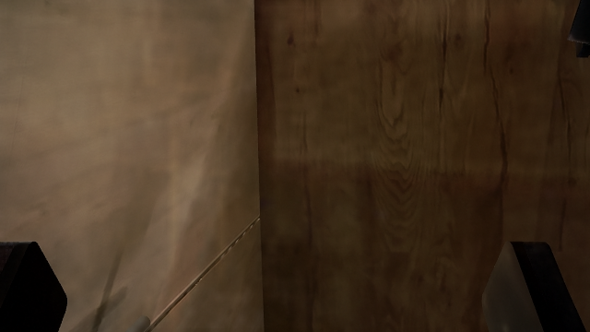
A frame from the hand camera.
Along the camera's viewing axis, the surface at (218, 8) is 0.646m out.
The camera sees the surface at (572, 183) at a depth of 0.792m.
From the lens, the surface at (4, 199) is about 0.346m away.
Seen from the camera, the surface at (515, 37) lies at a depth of 0.761m.
